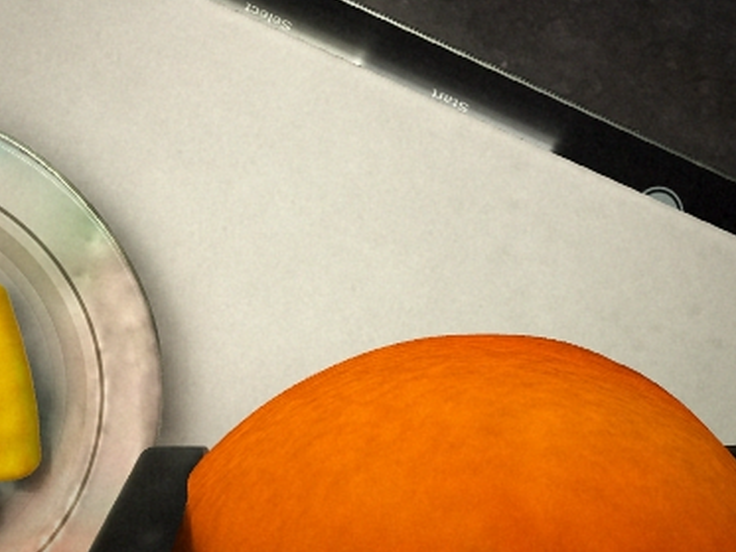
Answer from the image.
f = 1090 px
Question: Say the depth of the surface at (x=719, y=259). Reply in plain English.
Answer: The camera sees the surface at (x=719, y=259) at a depth of 13.1 inches.

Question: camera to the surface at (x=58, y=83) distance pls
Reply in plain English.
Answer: The distance from the camera to the surface at (x=58, y=83) is 11.7 inches.

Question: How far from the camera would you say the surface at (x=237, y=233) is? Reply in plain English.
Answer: From where the picture was taken, the surface at (x=237, y=233) is about 12.1 inches away.

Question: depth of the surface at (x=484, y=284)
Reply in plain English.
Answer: Looking through the camera, the surface at (x=484, y=284) is about 12.7 inches away.

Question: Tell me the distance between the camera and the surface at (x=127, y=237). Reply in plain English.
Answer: In this image, the depth of the surface at (x=127, y=237) is roughly 11.9 inches.

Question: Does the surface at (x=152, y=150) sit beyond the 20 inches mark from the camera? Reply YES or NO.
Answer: NO.

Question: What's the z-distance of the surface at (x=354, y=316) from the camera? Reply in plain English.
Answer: From the viewpoint of this photo, the surface at (x=354, y=316) is 12.5 inches away.

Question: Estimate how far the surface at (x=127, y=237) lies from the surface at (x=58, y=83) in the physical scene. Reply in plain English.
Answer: Taking depth into account, the surface at (x=58, y=83) and the surface at (x=127, y=237) are 1.8 inches apart.

